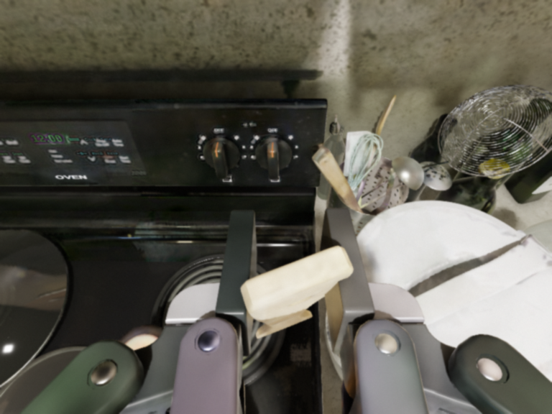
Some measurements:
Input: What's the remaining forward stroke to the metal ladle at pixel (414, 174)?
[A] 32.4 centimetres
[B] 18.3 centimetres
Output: A
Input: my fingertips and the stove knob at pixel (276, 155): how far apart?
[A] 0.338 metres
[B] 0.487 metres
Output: A
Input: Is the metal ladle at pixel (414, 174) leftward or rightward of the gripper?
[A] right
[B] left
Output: A
